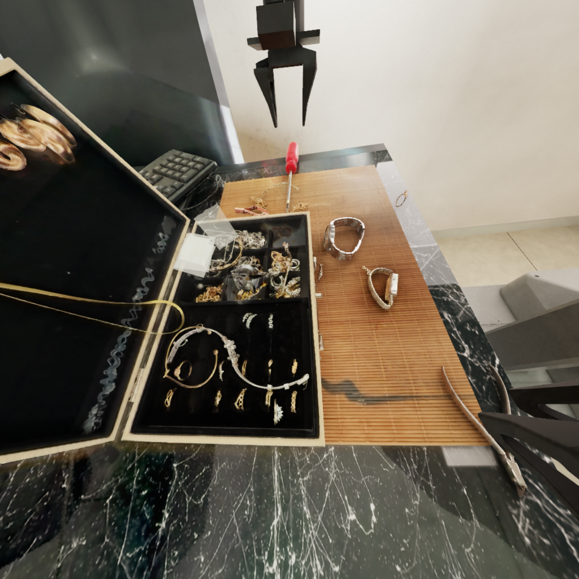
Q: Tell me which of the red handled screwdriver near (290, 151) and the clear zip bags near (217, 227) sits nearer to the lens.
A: The clear zip bags is nearer the lens.
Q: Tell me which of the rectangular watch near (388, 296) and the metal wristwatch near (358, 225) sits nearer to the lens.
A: The rectangular watch is nearer the lens.
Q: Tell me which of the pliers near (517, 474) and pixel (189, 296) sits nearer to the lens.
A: The pliers near (517, 474) is nearer the lens.
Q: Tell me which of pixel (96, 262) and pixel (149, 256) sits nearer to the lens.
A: Pixel (96, 262) is nearer the lens.
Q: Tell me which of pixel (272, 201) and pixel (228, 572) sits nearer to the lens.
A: Pixel (228, 572) is nearer the lens.
